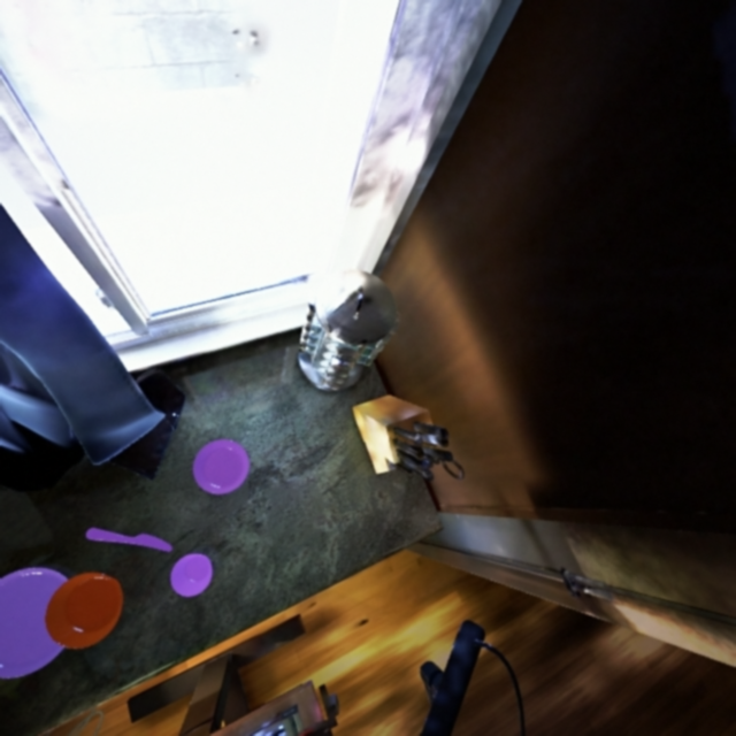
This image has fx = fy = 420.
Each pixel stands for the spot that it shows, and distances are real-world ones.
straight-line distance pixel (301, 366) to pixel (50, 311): 606mm
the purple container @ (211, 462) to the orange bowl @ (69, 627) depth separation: 220mm
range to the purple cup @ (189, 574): 902mm
